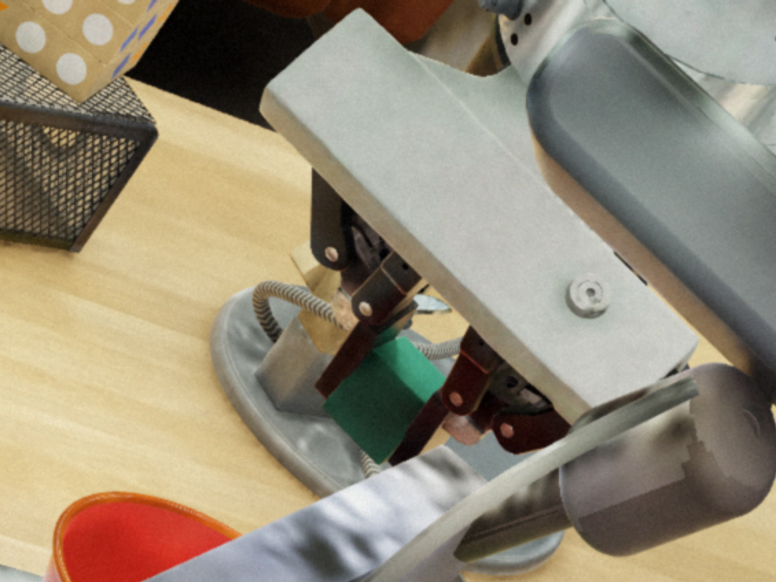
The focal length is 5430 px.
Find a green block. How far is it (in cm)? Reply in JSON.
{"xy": [383, 416], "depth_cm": 162.6}
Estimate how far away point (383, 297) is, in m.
1.596
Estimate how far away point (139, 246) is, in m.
1.983
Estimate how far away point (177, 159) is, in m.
2.056
